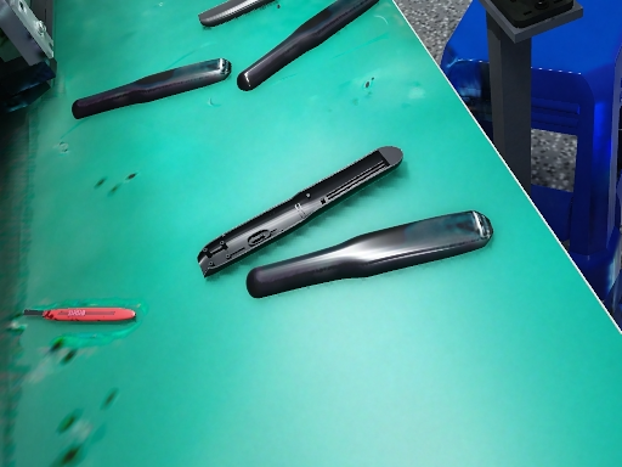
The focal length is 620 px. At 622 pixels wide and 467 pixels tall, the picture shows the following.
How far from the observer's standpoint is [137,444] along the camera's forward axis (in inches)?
20.91

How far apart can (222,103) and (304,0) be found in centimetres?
21.7

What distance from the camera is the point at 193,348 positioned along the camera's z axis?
0.575 metres

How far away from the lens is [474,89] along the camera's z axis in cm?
118.5

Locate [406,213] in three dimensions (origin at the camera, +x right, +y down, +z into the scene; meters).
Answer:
(0.092, -0.019, 0.603)

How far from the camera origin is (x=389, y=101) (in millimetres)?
706

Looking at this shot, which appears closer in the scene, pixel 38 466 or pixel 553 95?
pixel 38 466

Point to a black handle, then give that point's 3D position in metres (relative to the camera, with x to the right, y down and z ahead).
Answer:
(346, 262), at (0.033, 0.026, 0.566)

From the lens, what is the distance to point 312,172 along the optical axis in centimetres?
67.1

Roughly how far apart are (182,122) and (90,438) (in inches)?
15.86

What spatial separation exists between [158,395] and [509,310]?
0.313 meters

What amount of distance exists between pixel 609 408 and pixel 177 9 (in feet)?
2.692

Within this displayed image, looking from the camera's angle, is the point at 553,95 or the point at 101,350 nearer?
the point at 101,350

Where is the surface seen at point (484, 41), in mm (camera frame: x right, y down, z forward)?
(326, -360, 1170)

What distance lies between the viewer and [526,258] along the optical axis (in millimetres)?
537

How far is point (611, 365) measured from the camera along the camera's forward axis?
0.464 meters

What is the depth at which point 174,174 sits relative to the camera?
2.399ft

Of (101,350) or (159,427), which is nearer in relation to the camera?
(159,427)
